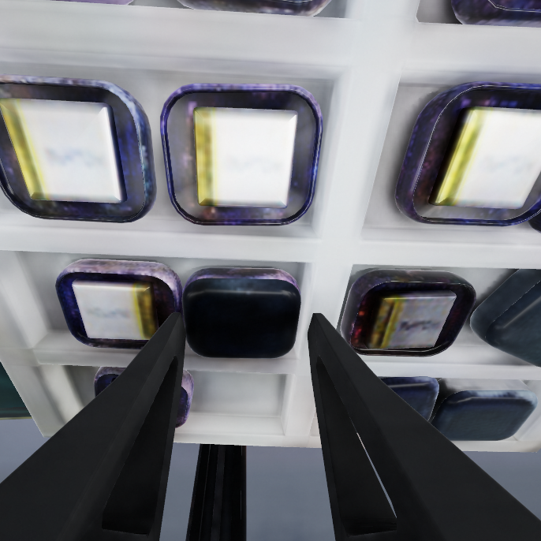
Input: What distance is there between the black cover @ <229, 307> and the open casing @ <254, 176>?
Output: Around 4.6 centimetres
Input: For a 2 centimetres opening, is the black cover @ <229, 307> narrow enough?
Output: No
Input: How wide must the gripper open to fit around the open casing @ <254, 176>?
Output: Around 4.6 centimetres
